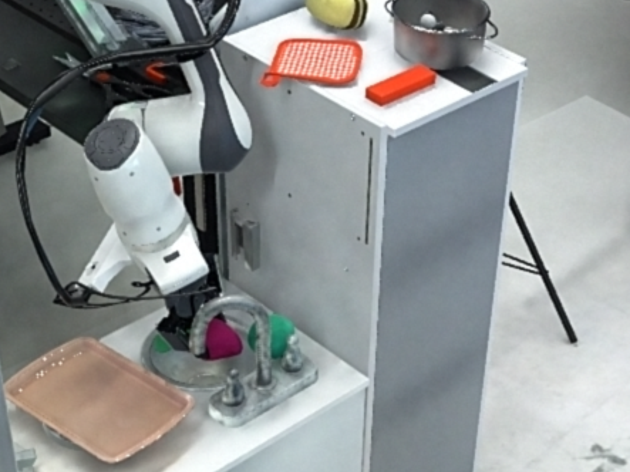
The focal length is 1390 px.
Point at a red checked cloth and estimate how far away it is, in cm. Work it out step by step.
Pixel: (349, 53)
Edge pixels: (271, 62), (360, 62)
Size in the image = 360 - 271 = 89 px
True size ≈ 10.8 cm
Depth = focal length * true size / size in the image = 1390 * 10.8 / 89 = 168.7 cm
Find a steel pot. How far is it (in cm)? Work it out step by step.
Pixel: (457, 13)
Edge pixels: (394, 38), (490, 15)
Size in the image = sqrt((490 - 394)^2 + (38 - 15)^2) = 99 px
True size ≈ 12.1 cm
Depth = focal length * true size / size in the image = 1390 * 12.1 / 99 = 169.9 cm
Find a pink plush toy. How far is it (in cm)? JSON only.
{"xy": [222, 336], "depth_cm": 183.8}
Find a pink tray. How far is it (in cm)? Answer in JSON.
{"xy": [77, 385], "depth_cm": 175.8}
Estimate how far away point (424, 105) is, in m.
1.639
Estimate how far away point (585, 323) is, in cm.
267.3
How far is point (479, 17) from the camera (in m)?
1.746
